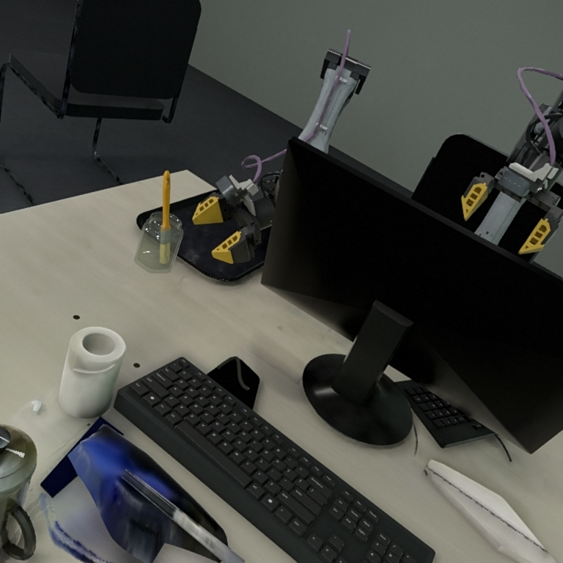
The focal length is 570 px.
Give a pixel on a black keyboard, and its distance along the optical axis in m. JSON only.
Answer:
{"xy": [221, 460], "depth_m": 0.717}

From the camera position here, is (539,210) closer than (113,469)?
No

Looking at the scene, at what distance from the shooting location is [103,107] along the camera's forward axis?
220.2cm

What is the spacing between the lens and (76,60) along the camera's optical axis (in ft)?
6.507

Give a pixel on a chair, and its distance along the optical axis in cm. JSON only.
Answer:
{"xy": [133, 39], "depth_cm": 207.6}

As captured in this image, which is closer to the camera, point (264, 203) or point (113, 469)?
point (113, 469)

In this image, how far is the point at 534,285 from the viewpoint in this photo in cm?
65.9

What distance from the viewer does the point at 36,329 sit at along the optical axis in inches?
32.52

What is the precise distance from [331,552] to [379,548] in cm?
7.3

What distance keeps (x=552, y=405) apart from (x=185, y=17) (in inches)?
77.44

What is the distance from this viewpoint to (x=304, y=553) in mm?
666

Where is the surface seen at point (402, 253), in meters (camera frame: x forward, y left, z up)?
(0.718, -0.152, 0.035)

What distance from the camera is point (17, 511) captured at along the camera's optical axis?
0.527 metres

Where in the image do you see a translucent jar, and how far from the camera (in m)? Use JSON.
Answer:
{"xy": [155, 245], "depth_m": 0.998}

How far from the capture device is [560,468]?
1.005 metres

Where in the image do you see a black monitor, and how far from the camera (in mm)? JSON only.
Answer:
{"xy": [416, 310], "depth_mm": 762}

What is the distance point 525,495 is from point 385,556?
0.342 metres

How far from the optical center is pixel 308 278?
0.853m

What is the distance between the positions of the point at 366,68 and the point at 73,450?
86.0 cm

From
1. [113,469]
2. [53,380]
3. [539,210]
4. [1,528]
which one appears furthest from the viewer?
[539,210]

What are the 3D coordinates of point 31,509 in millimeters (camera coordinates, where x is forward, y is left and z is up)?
(616, 269, -245)
